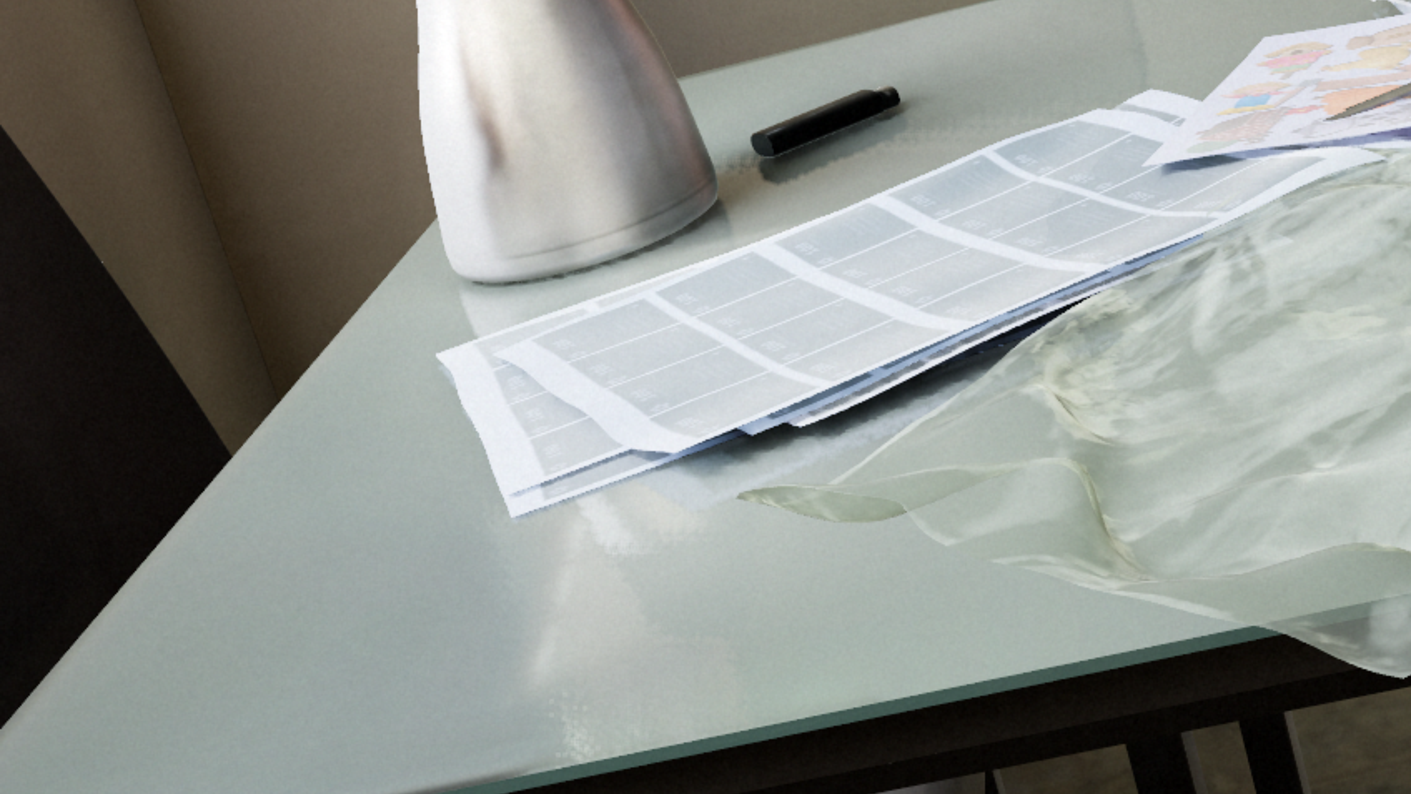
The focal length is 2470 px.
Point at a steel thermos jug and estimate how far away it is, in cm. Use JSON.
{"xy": [528, 124], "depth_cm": 111.8}
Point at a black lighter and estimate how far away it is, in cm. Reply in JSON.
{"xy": [782, 138], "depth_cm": 123.4}
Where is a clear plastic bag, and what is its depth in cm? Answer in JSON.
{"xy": [1150, 450], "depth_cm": 72.4}
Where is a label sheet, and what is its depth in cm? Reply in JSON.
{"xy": [751, 303], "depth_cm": 98.8}
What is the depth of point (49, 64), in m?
1.829
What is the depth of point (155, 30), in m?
2.051
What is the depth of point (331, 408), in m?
1.032
